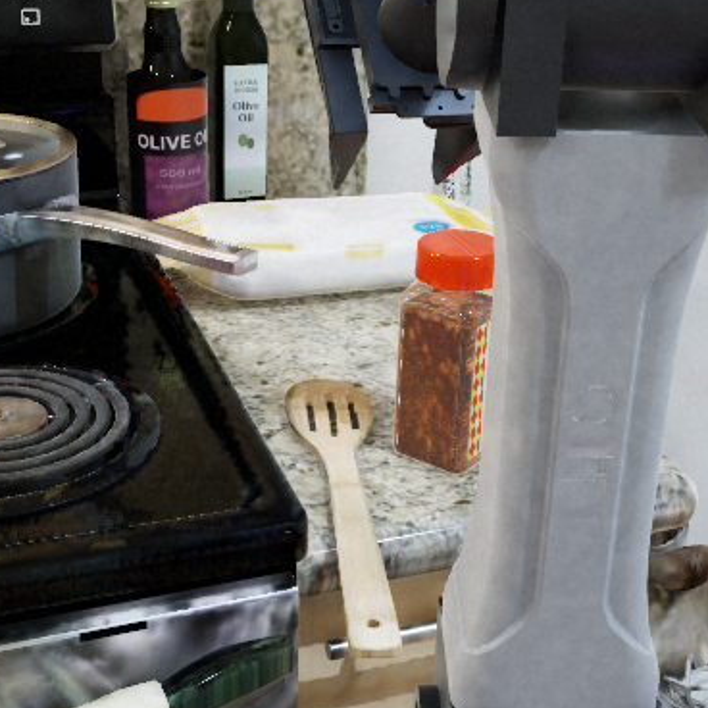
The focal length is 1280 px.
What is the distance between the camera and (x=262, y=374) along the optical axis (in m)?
0.96

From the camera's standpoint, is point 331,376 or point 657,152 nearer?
point 657,152

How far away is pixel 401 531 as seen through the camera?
776mm

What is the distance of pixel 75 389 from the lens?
2.604 ft

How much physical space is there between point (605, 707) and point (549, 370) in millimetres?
121

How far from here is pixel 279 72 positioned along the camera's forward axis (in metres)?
1.26

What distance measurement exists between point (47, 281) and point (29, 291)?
0.01 m

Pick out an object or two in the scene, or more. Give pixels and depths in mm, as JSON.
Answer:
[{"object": "wooden spatula", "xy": [362, 589], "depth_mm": 707}, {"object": "dark bottle", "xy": [166, 187], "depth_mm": 1145}]

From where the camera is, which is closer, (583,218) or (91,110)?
(583,218)

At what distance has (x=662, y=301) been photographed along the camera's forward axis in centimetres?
34.3

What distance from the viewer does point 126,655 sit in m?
0.66

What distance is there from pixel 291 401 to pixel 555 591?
20.65 inches

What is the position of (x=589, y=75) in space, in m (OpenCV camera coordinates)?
(0.059, -0.070, 0.318)

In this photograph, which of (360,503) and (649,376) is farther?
(360,503)

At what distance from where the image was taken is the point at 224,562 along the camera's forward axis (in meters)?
0.66

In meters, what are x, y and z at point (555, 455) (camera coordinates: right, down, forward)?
(0.057, 0.028, 0.364)

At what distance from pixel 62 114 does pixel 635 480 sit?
2.819 ft

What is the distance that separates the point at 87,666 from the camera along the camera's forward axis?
65.6cm
